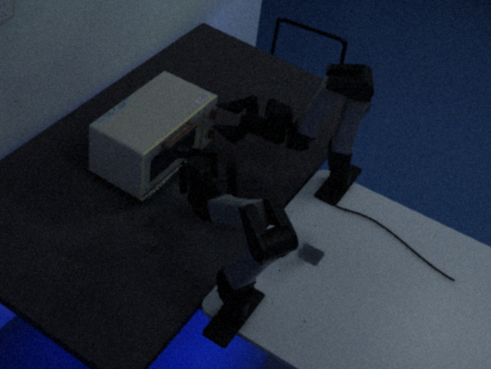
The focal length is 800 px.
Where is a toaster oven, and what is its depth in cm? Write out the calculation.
Location: (131, 138)
Endpoints: (102, 177), (199, 88)
Size in pixels = sqrt((199 - 102)**2 + (177 - 88)**2) = 132 px
Real size ~ 40.0 cm
Depth = focal length * real size / size in pixels = 800 * 40.0 / 132 = 242.4 cm
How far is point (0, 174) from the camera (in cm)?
239.0
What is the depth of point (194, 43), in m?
2.994
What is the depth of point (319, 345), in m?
1.945
